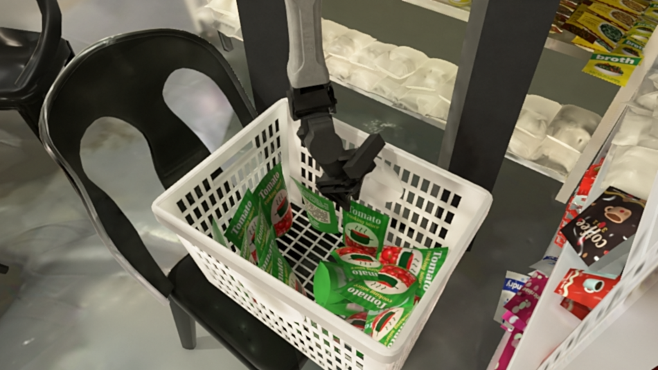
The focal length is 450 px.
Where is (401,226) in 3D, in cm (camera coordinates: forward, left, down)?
(152.5, -24.8, 14.1)

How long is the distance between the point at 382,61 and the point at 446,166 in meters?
0.760

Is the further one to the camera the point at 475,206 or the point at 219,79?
the point at 219,79

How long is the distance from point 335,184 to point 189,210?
0.274 meters

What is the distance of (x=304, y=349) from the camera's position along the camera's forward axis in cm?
86.8

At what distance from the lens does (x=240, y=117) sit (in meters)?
1.077

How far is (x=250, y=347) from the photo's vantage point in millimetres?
874

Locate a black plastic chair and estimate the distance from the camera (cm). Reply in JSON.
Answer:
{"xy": [118, 67], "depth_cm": 88.3}

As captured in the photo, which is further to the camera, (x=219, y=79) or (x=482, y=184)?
(x=482, y=184)

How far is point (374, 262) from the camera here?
92.3cm

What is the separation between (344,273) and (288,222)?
0.227m

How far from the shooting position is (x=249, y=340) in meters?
0.884

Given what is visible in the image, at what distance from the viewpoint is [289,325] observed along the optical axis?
0.902 meters

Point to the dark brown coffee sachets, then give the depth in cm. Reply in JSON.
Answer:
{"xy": [589, 239], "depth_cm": 80.1}

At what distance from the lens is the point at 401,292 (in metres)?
0.836

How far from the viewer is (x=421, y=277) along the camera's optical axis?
0.895 meters

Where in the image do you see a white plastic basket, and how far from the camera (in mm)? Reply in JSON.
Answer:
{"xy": [467, 215], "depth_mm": 806}

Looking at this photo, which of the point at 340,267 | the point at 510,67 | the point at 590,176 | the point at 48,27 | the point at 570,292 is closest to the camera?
the point at 570,292

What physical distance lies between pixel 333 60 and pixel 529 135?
0.917 meters

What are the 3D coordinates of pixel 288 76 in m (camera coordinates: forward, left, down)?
(0.774, 0.069, -0.187)

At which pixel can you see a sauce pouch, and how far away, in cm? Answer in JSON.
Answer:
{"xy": [357, 263], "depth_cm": 90.3}
